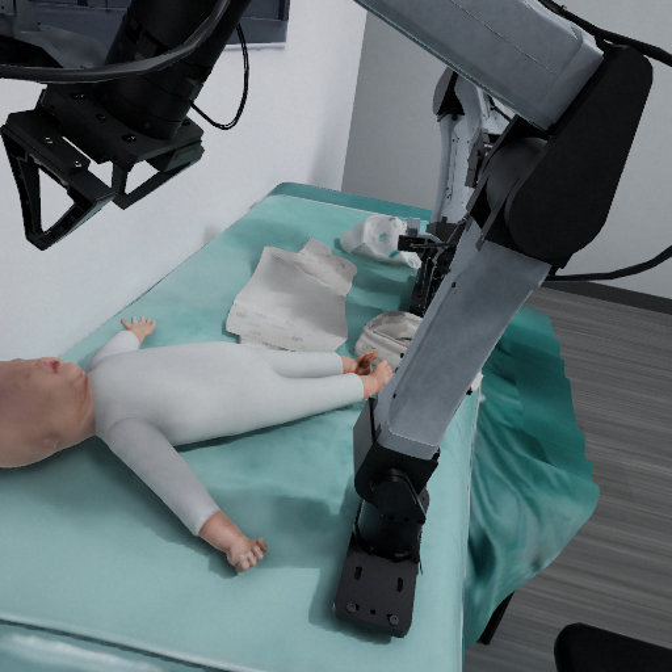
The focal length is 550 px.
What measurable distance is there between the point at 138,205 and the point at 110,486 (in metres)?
0.597

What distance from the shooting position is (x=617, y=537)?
5.105 feet

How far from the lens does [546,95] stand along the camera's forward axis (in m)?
0.328

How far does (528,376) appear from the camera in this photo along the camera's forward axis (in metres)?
1.188

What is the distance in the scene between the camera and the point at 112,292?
1.001 meters

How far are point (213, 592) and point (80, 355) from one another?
1.428 feet

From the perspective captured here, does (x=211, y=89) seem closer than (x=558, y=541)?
No

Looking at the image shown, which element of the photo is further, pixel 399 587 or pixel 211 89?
pixel 211 89

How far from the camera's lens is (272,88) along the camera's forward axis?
1.591 m

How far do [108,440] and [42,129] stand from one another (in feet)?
1.155

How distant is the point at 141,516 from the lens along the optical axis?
571mm

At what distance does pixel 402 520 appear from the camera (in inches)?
19.58

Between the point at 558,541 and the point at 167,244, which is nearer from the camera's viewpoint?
the point at 558,541

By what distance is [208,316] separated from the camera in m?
0.939

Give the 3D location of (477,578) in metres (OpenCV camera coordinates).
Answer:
(0.204, 0.351, 0.800)

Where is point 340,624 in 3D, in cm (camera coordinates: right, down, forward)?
(0.4, 26.2, 50.2)

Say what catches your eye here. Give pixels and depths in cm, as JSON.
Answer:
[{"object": "off-white cloth", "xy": [295, 298], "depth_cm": 103.9}, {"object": "baby doll", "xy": [58, 416], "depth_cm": 56.5}]

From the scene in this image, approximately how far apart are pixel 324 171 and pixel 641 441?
1.718 metres
